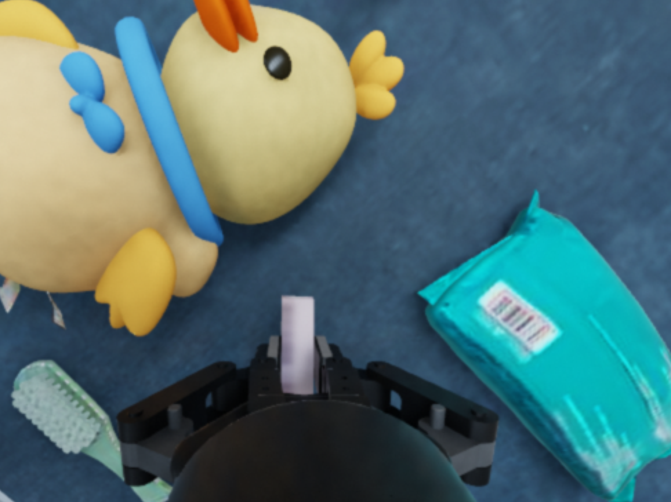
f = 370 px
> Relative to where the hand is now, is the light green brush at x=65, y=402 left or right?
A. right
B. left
B.
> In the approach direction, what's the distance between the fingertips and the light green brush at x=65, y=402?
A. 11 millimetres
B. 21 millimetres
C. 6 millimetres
B.
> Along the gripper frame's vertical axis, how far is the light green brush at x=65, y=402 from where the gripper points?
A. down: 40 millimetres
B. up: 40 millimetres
A.
